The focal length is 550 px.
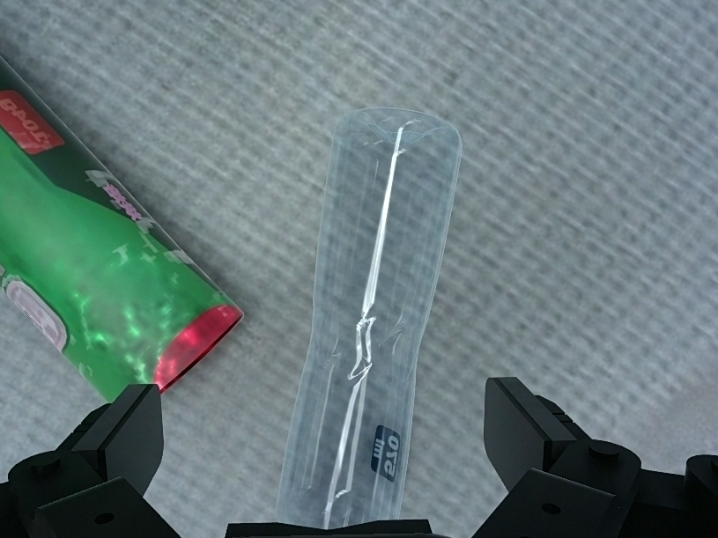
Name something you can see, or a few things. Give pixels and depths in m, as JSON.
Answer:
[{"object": "green chips canister", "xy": [91, 229], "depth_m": 0.208}, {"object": "clear water bottle", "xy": [400, 161], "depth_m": 0.224}]

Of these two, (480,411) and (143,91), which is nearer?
(143,91)

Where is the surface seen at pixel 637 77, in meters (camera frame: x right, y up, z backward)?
(0.144, 0.099, -0.295)

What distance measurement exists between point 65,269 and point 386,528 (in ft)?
0.560

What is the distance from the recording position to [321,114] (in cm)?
27.8

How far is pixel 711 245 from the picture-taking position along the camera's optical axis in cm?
30.2

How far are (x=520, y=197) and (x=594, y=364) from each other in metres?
0.096

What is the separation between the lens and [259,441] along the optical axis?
0.279m

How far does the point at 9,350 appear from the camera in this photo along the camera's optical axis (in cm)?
26.4

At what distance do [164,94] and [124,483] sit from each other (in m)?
0.231

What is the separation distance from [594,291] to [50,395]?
28.4 centimetres

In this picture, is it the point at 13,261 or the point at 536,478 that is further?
the point at 13,261

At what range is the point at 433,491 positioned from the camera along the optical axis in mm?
289

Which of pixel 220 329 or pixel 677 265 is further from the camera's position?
pixel 677 265

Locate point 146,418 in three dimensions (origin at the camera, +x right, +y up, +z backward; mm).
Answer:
(-51, -36, -129)

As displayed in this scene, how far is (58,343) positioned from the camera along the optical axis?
0.214m

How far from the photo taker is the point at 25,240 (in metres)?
0.201

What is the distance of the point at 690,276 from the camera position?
11.85 inches
